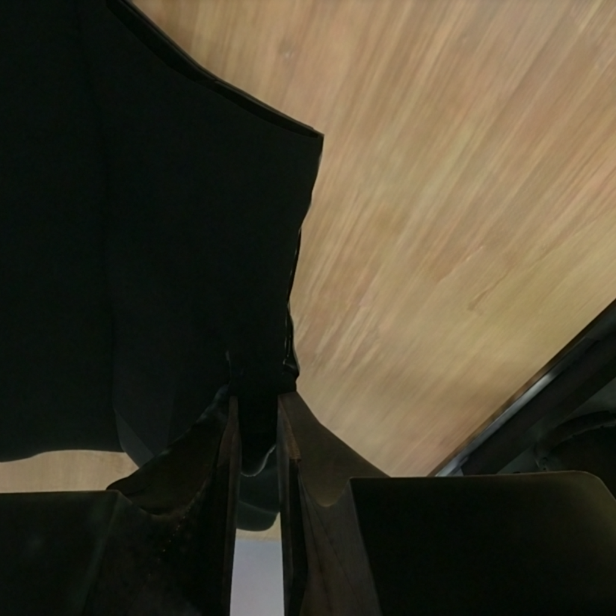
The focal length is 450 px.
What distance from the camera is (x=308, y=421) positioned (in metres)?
0.112

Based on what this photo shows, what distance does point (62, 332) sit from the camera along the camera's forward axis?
16.8 centimetres

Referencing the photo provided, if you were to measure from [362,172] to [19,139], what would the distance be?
0.390 ft

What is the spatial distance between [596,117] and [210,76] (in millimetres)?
157

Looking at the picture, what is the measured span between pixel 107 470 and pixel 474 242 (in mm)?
286

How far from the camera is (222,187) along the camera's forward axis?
0.110 metres

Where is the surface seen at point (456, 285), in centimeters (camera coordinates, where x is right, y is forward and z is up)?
(7.6, 23.2, 1.2)

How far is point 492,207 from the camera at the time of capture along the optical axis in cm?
20.2

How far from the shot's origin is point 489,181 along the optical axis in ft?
0.634

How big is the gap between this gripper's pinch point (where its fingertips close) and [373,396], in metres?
0.162

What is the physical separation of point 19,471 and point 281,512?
283 millimetres

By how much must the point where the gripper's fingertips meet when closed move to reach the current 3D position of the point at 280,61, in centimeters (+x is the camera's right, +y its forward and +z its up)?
(0.6, 1.2, 10.7)

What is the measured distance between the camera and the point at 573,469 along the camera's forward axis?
27.5 centimetres

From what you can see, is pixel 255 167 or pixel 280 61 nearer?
pixel 255 167

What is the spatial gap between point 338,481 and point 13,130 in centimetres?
12.2

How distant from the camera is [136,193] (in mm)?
129

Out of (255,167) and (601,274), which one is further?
(601,274)

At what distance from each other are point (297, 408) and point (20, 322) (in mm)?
110

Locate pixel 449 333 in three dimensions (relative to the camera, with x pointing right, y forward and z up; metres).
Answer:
(0.080, 0.256, -0.015)

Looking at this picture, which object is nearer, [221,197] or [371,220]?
[221,197]

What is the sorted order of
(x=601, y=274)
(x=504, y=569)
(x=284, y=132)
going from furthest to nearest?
(x=601, y=274), (x=284, y=132), (x=504, y=569)

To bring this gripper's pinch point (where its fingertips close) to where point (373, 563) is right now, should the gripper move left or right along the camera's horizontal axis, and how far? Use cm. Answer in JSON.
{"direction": "right", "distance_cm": 2.0}

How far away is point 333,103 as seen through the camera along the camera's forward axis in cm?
16.6

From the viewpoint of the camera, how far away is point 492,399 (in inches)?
11.97

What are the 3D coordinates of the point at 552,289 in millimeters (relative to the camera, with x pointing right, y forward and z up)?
(130, 240, 10)

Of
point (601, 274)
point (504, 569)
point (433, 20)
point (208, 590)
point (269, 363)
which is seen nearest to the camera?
point (504, 569)

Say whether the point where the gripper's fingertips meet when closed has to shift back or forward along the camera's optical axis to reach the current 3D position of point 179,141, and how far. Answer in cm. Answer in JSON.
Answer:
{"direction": "back", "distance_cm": 3.4}
